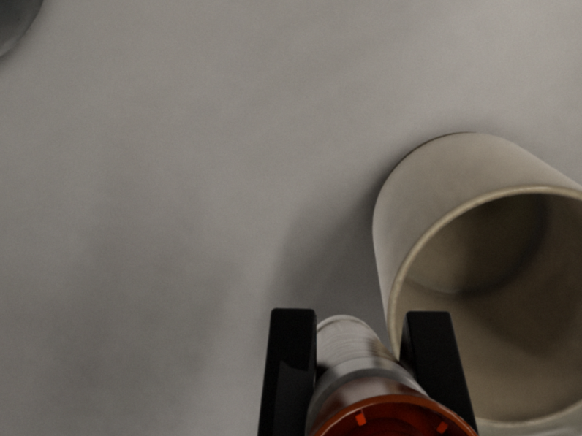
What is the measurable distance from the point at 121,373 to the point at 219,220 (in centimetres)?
9.1

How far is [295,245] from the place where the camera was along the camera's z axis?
0.307 meters

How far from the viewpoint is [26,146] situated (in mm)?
301

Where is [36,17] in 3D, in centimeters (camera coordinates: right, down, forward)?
(-10.3, -8.1, 28.5)

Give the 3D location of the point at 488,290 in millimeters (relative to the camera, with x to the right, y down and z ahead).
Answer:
(88, 32, 305)

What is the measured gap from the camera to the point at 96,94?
293mm

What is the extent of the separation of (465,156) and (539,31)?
78 millimetres

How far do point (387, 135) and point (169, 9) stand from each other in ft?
0.336

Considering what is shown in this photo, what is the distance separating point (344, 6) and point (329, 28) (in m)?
0.010

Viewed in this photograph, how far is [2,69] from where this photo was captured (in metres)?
0.292

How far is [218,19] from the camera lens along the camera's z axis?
11.10 inches

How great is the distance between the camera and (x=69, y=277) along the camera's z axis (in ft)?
1.042

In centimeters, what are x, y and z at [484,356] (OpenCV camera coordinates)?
(7.2, 5.2, 25.5)

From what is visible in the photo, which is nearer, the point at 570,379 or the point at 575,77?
the point at 570,379

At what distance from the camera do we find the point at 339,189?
299 mm

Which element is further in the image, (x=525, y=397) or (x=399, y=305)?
(x=399, y=305)

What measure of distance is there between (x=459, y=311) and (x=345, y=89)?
0.106 metres

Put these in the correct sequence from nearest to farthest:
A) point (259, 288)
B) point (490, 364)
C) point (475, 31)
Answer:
point (490, 364) < point (475, 31) < point (259, 288)

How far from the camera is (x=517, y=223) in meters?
0.297

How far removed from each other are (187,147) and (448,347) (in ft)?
0.706

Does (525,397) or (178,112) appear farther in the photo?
(178,112)

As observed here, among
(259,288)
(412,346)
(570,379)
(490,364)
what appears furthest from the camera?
(259,288)

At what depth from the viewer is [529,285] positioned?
0.288 meters
